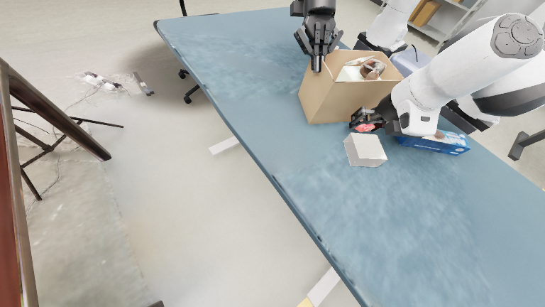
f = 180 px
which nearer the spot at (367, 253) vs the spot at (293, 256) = The spot at (367, 253).
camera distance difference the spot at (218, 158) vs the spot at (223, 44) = 0.578 m.
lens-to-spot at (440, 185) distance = 0.510 m.
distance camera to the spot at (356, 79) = 0.508 m.
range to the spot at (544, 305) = 0.384 m.
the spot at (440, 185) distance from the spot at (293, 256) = 0.799 m.
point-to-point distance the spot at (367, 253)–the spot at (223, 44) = 0.802 m.
